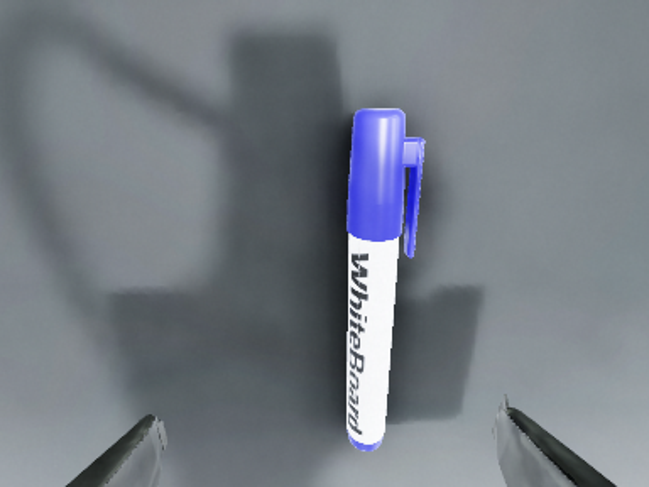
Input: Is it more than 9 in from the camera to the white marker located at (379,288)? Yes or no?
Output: No
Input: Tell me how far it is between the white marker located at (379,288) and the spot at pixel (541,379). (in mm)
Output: About 98 mm
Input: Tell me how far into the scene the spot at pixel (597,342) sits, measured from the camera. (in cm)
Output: About 14.2 cm
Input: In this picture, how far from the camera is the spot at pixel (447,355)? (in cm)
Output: About 14.2 cm
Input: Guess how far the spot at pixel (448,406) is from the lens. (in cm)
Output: About 15.3 cm
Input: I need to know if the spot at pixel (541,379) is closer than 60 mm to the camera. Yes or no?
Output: No
